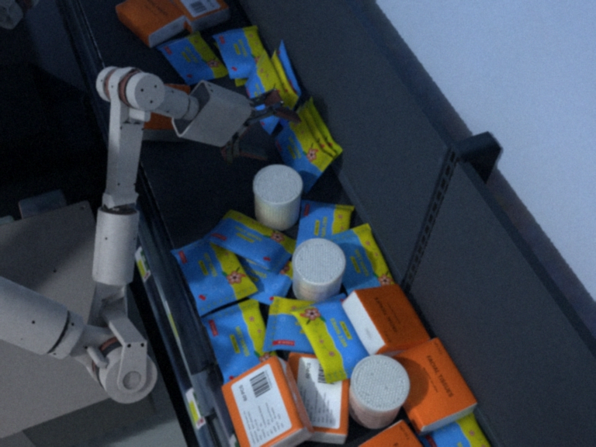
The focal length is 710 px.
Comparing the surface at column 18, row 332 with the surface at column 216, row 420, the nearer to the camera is the surface at column 18, row 332.
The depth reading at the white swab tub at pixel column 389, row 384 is 91.9 cm.
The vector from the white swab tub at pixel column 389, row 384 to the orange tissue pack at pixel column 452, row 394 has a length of 10.0 cm.
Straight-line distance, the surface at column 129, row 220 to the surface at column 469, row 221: 42.8 cm.
